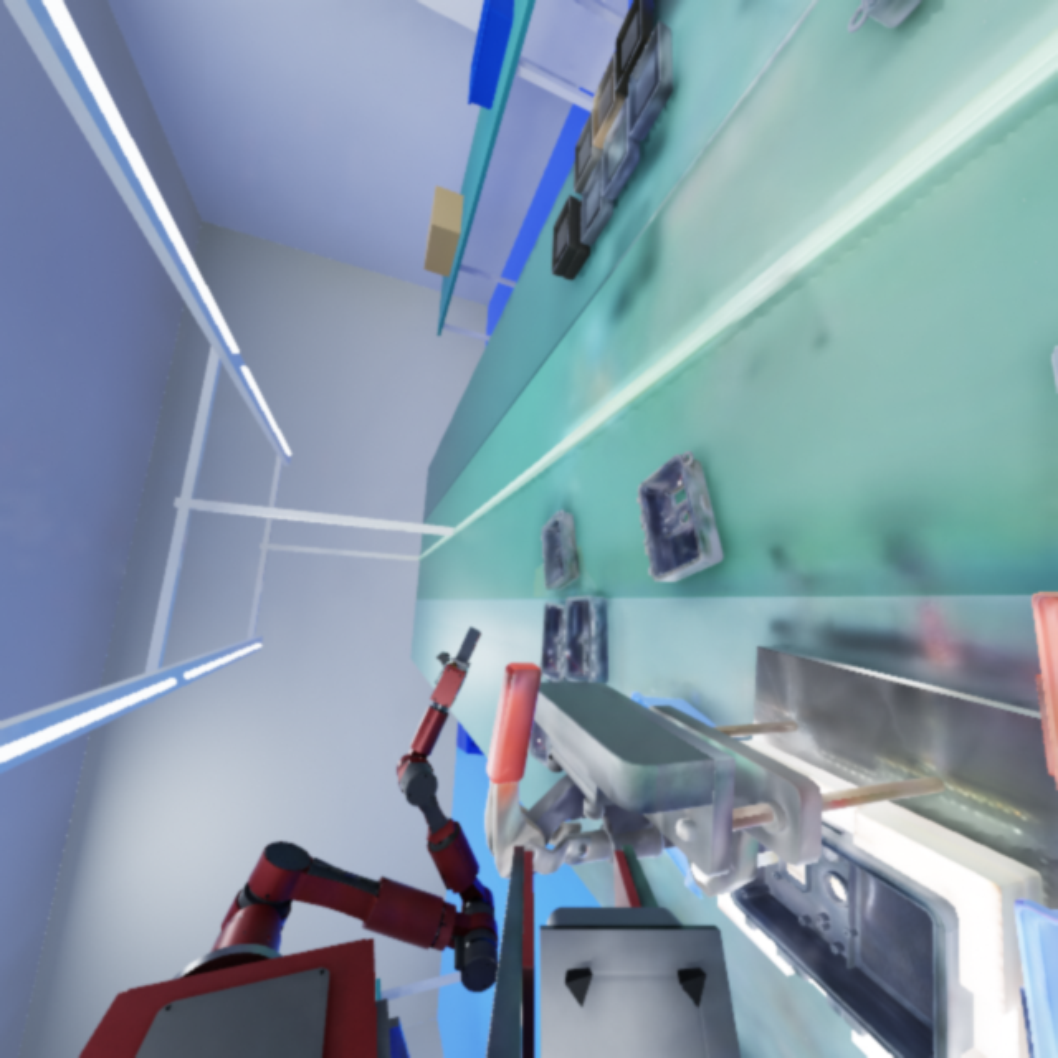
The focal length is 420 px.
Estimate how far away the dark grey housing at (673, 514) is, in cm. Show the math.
True size ≈ 14.2 cm
Endpoints: (662, 465), (688, 575)
Apparent size = √((688 - 662)² + (575 - 465)²) = 113 px
Depth = focal length × true size / apparent size = 420 × 14.2 / 113 = 52.8 cm
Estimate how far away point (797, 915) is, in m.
0.317
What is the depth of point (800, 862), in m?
0.207
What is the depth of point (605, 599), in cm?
68.4
